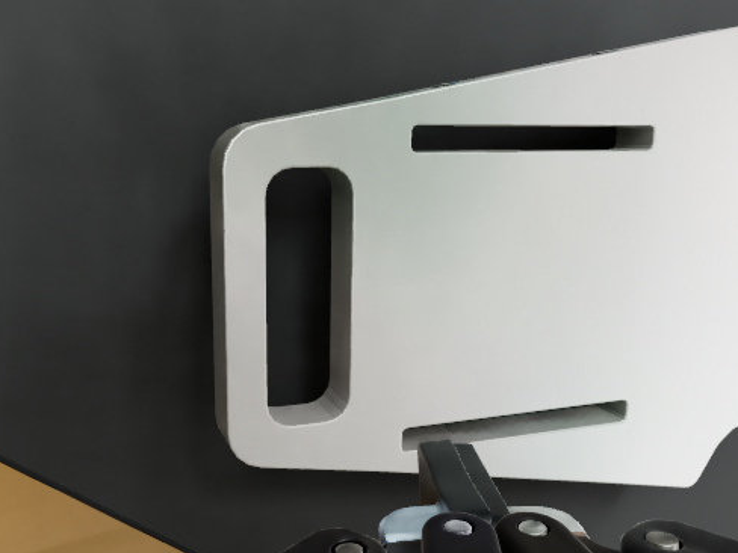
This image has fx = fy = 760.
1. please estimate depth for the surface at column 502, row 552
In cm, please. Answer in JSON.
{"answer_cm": 12.0}
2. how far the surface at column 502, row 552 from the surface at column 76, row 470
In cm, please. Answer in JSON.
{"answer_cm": 20.7}
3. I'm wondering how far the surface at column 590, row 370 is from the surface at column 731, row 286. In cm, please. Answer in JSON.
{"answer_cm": 7.3}
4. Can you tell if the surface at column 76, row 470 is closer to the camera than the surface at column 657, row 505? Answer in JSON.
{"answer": true}
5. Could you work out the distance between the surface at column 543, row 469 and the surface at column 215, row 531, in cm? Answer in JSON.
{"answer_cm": 13.5}
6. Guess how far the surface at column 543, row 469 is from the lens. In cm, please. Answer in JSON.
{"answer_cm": 30.6}
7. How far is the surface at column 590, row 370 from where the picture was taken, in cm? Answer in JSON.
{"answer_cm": 30.6}
